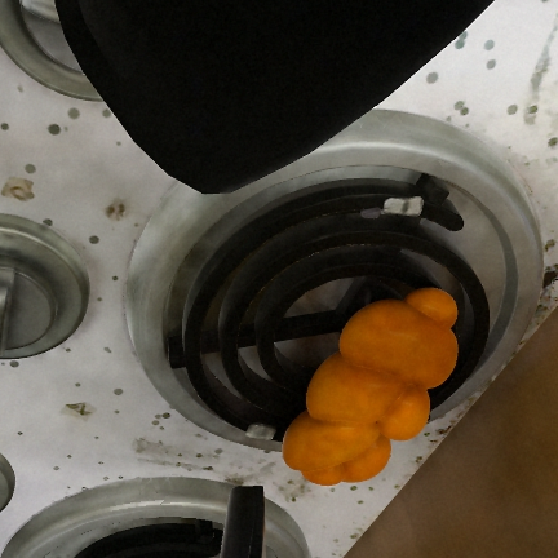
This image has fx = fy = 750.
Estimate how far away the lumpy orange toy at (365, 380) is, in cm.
22.6
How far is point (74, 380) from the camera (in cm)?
25.8
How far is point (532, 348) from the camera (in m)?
0.267
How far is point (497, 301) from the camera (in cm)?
24.8
